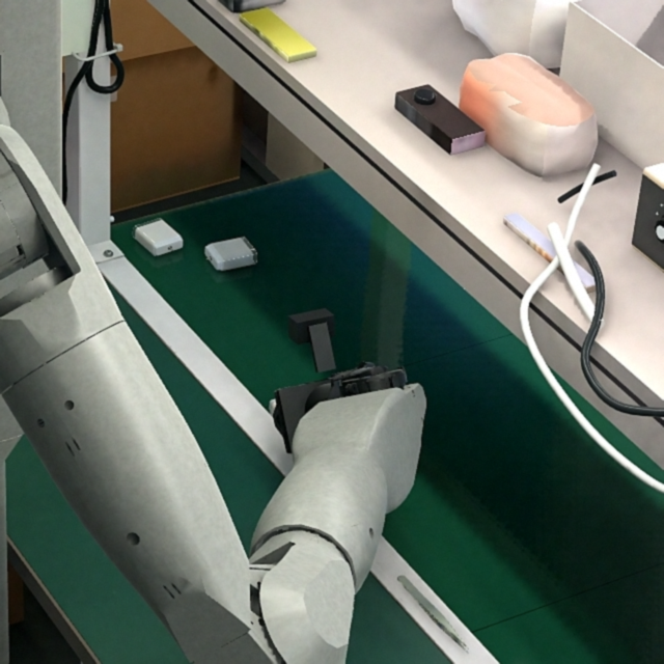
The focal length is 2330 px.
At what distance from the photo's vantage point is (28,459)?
248.1 cm

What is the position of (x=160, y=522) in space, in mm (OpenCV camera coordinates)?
(-132, 147, 1801)

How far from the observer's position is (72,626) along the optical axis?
89.57 inches

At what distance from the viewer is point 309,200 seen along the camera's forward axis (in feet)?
9.661

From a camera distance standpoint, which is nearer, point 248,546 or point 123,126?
point 248,546

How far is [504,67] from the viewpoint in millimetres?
2244

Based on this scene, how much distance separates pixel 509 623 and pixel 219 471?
366 millimetres

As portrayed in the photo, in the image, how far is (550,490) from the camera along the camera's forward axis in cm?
249.8

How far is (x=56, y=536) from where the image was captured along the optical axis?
2.380 meters

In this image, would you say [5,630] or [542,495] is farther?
[542,495]

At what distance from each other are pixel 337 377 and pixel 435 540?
0.734 ft

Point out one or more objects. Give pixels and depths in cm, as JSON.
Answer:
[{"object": "peach packet", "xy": [502, 89], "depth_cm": 221.2}, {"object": "black box", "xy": [423, 112], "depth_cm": 225.4}, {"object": "yellow flat box", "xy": [285, 48], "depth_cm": 236.4}, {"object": "pale lavender bar", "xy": [525, 231], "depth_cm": 210.9}, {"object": "light grey block", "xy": [226, 254], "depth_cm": 280.0}]

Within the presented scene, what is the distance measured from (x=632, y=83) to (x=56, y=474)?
0.719 m

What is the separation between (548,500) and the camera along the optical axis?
97.75 inches

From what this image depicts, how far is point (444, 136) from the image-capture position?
87.65 inches

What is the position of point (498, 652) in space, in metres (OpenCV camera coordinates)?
(0.163, 0.313, 2.286)

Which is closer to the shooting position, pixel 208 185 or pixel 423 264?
pixel 423 264

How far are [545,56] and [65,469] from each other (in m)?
0.783
